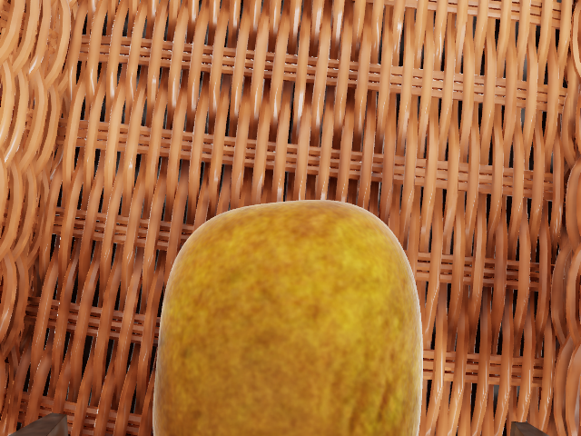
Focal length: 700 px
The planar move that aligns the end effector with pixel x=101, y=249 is 48 millimeters left and 18 millimeters up.
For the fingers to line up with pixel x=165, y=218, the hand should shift 33 millimeters left.
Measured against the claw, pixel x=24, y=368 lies left.
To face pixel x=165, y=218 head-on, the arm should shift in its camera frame up.
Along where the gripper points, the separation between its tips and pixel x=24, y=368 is 42 millimeters.
